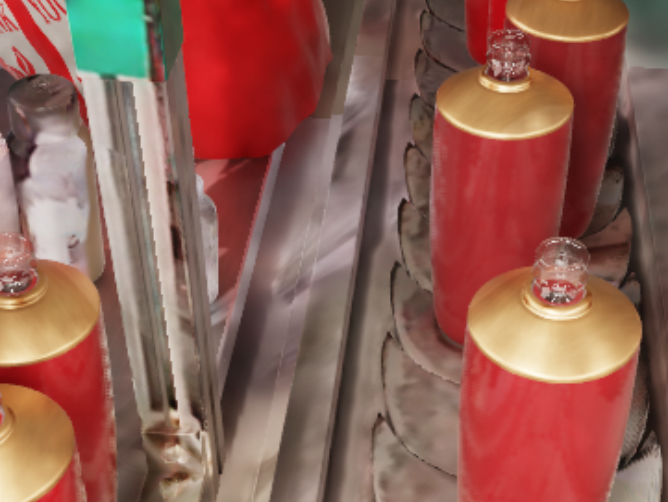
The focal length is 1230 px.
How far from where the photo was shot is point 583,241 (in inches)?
34.58

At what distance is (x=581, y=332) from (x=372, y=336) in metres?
0.30

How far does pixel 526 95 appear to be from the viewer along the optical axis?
68.6 centimetres

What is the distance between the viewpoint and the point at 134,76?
1.897 ft

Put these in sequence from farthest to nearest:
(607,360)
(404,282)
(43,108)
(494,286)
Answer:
(404,282) > (43,108) > (494,286) > (607,360)

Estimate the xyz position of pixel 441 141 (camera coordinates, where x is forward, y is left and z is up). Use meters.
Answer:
(0.706, -0.061, 0.062)

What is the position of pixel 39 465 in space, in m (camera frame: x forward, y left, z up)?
(0.519, 0.124, -0.091)

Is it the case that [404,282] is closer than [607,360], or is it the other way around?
[607,360]

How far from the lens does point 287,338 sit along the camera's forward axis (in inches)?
34.52

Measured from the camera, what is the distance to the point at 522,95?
68.5 centimetres

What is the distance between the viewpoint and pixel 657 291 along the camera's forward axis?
2.709 feet

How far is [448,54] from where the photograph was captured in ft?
3.59

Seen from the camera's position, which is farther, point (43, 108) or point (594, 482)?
point (43, 108)

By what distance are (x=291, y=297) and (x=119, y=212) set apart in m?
0.30

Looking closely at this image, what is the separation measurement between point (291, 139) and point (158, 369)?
0.43 meters

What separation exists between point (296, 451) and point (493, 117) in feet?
0.72

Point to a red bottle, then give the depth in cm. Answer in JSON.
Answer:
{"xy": [478, 238], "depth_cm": 72.1}

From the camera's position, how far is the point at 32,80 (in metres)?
0.81
